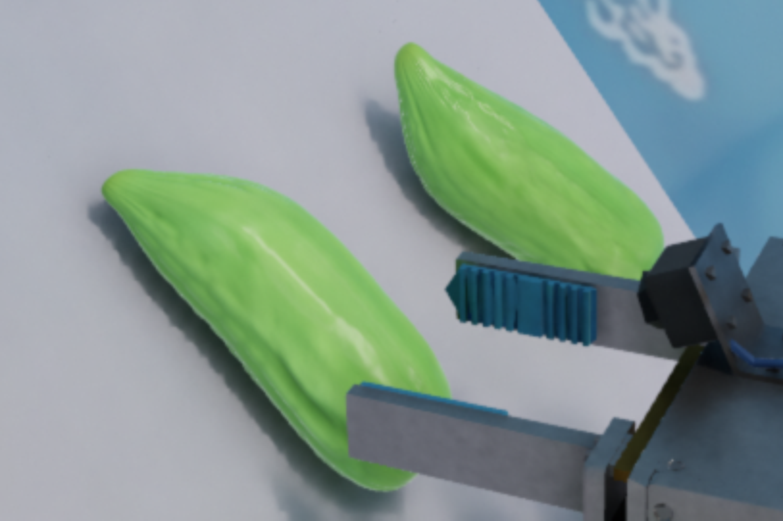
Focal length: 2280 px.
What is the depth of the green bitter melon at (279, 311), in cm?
71.2
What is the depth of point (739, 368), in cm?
64.4
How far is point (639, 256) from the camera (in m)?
0.841
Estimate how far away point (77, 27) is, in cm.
76.4
